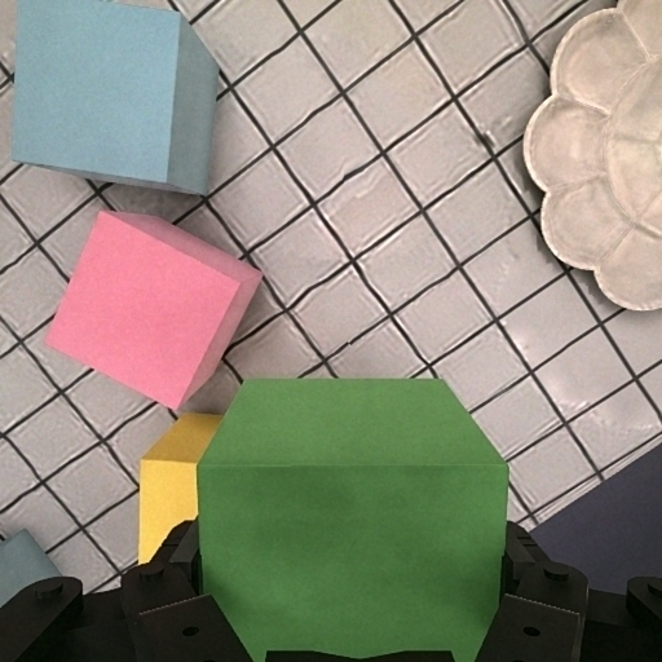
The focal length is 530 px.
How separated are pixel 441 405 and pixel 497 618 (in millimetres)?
74

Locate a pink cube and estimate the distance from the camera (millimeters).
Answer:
(171, 320), 244 millimeters

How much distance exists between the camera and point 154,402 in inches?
12.74

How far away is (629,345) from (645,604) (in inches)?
9.52

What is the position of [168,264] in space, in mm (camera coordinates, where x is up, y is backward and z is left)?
(30, -240, 73)

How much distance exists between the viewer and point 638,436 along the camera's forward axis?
1.043 ft

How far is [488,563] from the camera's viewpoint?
0.12 metres

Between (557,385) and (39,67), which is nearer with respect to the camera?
(39,67)

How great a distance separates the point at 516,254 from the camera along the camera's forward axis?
0.990 ft

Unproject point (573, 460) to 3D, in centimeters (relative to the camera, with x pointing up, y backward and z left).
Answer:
(-7.8, -32.2, -14.6)

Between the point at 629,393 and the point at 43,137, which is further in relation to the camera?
the point at 629,393

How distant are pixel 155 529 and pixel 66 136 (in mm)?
186

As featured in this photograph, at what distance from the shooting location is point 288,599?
4.81 inches

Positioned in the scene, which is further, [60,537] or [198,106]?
[60,537]

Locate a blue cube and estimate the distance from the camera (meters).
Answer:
(149,97), 0.228 meters

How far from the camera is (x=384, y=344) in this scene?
0.31 metres

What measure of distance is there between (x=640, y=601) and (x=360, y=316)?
8.75 inches

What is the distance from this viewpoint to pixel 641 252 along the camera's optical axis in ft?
0.96

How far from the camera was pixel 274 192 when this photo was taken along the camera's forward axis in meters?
0.30
